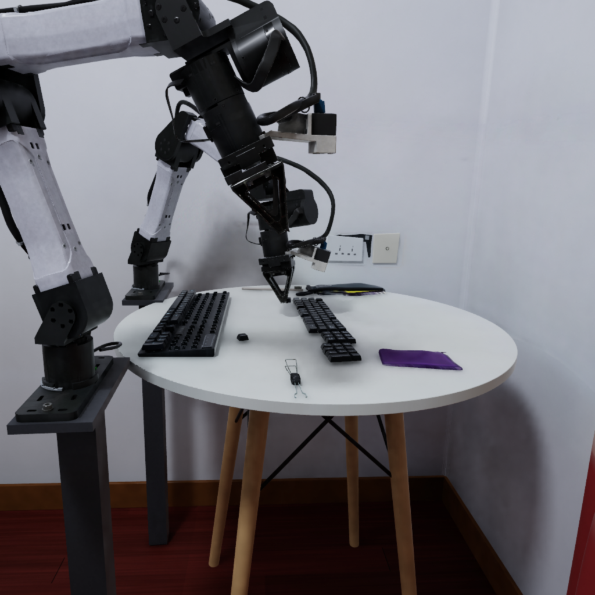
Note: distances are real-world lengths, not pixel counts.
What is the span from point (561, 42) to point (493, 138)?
12.50 inches

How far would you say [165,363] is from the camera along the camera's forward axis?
30.88 inches

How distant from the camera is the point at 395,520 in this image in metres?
1.003

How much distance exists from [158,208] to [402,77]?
76.6 cm

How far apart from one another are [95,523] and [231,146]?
55.7 cm

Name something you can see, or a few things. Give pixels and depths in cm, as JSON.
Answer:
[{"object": "cream wall plate", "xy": [386, 249], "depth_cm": 145.8}, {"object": "white wall socket", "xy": [344, 244], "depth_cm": 144.3}, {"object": "black keyboard", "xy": [199, 336], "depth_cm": 87.4}]

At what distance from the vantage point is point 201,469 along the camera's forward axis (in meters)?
1.582

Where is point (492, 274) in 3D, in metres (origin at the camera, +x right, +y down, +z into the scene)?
(0.535, -0.063, 1.347)

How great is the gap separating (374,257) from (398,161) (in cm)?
28.3

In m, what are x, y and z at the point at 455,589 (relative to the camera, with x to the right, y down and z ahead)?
(0.417, 0.771, 1.297)

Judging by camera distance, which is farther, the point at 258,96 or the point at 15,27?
the point at 258,96

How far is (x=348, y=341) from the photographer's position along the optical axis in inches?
35.36

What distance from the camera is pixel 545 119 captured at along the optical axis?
110.4 centimetres

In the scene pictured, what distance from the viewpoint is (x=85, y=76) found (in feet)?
4.260

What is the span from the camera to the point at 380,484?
163.2 centimetres

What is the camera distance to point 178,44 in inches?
20.53

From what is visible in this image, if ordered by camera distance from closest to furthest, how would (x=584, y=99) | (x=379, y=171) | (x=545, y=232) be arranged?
(x=584, y=99)
(x=545, y=232)
(x=379, y=171)

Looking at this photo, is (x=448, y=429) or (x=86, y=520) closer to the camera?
(x=86, y=520)
